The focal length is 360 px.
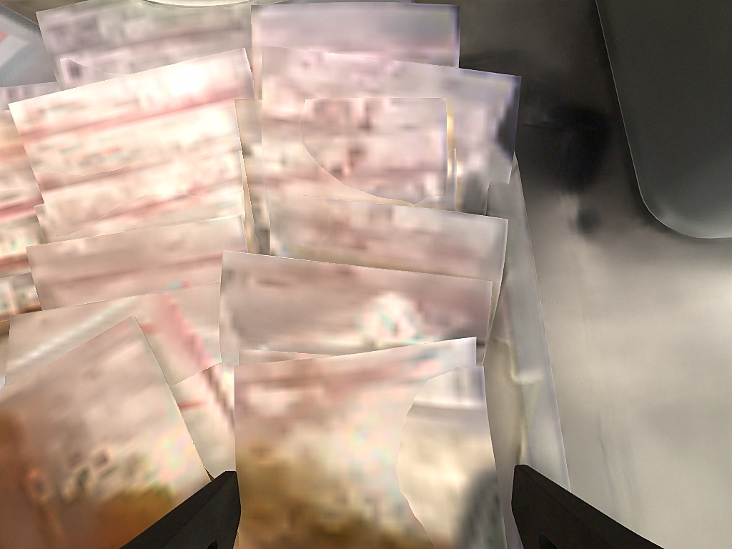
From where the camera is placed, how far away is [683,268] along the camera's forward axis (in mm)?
188

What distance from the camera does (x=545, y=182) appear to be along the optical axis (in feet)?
0.655

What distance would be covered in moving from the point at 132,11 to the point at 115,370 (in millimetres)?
119

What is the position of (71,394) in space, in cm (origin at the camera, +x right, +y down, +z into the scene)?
(-9.2, 3.8, 11.3)

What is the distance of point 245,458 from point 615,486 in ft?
0.542

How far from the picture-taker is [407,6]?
0.117m

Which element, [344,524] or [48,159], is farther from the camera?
[48,159]

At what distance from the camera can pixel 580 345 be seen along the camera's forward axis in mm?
179

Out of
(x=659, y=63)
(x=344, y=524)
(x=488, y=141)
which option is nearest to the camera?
(x=344, y=524)

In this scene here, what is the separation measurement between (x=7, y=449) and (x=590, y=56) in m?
0.324

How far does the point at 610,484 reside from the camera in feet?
0.540

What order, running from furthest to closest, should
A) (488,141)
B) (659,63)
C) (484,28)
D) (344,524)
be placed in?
(484,28), (659,63), (488,141), (344,524)

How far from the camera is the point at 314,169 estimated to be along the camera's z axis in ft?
0.407

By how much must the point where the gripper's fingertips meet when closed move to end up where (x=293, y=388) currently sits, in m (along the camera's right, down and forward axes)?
(-0.023, -0.025, 0.004)

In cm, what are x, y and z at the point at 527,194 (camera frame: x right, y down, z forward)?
(8.8, -4.4, 19.8)

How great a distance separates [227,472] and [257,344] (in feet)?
0.117

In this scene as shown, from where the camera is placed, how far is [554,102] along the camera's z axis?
0.212 meters

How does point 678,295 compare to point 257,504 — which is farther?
point 678,295

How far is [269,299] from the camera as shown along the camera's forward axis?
11.2 cm

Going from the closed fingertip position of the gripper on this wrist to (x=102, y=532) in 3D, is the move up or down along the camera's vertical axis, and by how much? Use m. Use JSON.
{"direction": "down", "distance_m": 0.018}

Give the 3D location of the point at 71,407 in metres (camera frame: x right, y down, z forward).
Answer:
(-0.091, 0.041, 0.113)

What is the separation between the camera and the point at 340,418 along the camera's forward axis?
99 mm

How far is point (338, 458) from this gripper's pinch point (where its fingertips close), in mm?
12

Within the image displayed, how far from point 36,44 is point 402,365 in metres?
0.259

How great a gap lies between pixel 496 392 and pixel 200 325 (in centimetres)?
10.1

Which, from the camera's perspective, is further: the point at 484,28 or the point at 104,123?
the point at 484,28

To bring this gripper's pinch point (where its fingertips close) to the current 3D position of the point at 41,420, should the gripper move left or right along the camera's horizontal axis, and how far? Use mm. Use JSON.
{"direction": "left", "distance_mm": 102}
